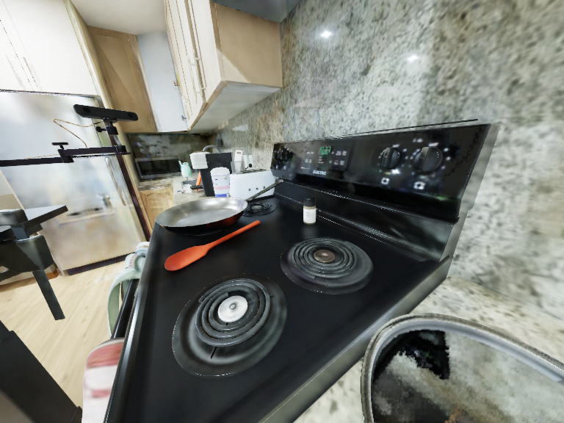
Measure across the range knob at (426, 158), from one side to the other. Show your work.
Real span ≈ 4.7 cm
Opposite edges: (419, 150), (436, 168)
Span in pixels = √((436 − 419)² + (168 − 150)²) = 25 px
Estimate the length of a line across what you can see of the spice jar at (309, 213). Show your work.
Real span ≈ 9.7 cm
Opposite edges: (309, 196), (309, 224)
Span in pixels = 224 − 196 = 28 px
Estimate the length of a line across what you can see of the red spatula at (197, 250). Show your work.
Real span ≈ 30.3 cm
Opposite edges: (165, 267), (258, 220)
Span in pixels = √((258 − 165)² + (267 − 220)²) = 104 px
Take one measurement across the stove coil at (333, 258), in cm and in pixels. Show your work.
Real span ≈ 15.2 cm
Opposite edges: (290, 258), (358, 258)
Span in pixels = 358 − 290 = 68 px
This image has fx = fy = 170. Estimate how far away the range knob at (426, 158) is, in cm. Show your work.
Distance = focal length × real span / span in pixels = 170 × 4.7 / 25 = 32.0 cm
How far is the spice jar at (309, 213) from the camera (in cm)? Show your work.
Distance = focal length × real span / span in pixels = 170 × 9.7 / 28 = 58.9 cm
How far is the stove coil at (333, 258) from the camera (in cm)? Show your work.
Distance = focal length × real span / span in pixels = 170 × 15.2 / 68 = 38.0 cm
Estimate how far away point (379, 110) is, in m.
0.491
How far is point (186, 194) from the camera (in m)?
1.392
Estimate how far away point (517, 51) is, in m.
0.288
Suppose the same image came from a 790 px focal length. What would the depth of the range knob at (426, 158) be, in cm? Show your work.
Distance = focal length × real span / span in pixels = 790 × 4.7 / 25 = 148.5 cm
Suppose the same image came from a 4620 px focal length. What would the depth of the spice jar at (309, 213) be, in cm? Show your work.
Distance = focal length × real span / span in pixels = 4620 × 9.7 / 28 = 1600.5 cm
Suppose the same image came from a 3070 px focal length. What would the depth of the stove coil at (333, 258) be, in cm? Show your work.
Distance = focal length × real span / span in pixels = 3070 × 15.2 / 68 = 686.2 cm
